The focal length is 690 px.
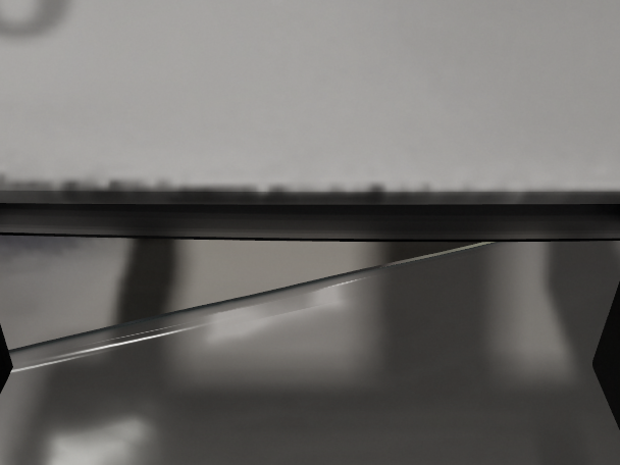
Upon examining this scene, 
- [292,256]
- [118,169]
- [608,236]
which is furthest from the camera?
[292,256]

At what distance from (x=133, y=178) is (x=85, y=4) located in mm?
19

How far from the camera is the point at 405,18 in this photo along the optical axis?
0.238ft

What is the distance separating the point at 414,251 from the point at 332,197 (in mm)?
92

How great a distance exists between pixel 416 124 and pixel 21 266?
121mm

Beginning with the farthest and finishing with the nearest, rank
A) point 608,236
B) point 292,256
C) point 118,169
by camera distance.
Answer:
point 292,256, point 608,236, point 118,169

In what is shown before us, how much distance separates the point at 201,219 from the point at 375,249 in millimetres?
81

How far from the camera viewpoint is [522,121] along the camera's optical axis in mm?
72

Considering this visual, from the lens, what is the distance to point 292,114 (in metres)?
0.072

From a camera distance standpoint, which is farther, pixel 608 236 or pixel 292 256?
pixel 292 256

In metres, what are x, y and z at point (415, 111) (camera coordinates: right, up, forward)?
(0.011, 0.013, 0.072)

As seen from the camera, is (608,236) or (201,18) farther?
(608,236)

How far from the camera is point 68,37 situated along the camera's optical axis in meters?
0.072

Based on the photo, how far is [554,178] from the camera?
0.071m

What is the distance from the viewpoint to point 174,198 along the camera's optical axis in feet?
0.234

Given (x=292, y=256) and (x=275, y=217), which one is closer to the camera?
(x=275, y=217)

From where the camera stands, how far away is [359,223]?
0.285ft

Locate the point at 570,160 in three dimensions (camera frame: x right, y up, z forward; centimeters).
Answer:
(2.7, 0.7, 7.1)

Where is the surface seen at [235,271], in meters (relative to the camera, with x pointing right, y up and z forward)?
(-0.017, -0.009, 0.160)

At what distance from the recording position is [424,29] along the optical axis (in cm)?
7.2

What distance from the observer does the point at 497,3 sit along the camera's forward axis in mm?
72

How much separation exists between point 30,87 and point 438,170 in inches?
1.70
